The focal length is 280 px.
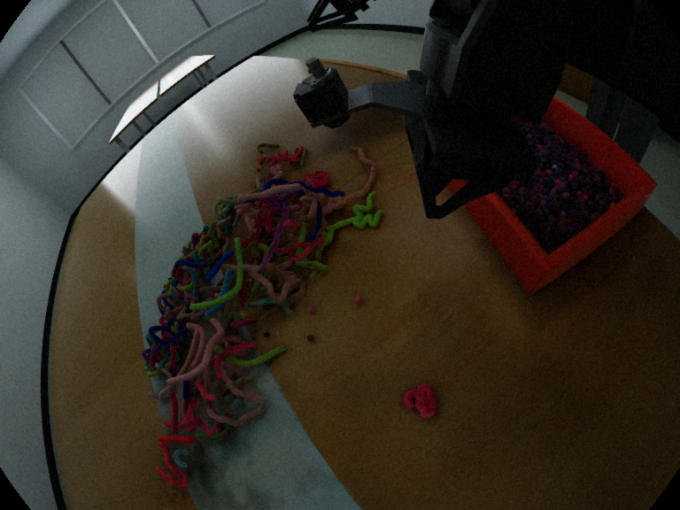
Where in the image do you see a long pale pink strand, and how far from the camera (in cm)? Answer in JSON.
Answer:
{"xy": [328, 209], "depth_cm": 34.8}

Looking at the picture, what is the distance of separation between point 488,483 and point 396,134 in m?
0.467

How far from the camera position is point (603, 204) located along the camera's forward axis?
0.219 m

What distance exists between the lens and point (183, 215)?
1.601 ft

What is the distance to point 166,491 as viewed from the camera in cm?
21.8

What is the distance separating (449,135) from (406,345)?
0.191 meters

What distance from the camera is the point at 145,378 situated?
320mm

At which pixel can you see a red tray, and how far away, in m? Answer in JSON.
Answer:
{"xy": [494, 213], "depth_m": 0.237}

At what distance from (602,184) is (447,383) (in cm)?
32.1

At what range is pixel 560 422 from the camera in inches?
6.25

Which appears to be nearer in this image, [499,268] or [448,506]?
[448,506]

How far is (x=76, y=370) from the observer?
389mm

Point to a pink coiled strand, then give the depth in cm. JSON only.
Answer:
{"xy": [420, 396], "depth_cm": 21.3}

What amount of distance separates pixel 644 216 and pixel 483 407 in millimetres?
336

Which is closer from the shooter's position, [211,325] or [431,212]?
[431,212]

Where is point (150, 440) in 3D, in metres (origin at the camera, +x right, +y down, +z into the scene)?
(-0.271, 0.265, 0.264)

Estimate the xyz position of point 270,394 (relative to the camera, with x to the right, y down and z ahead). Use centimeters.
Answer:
(-7.4, 14.8, 26.1)

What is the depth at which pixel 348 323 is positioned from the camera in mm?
278

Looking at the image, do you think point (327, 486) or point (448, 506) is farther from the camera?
point (327, 486)

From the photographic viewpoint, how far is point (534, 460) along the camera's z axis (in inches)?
5.93
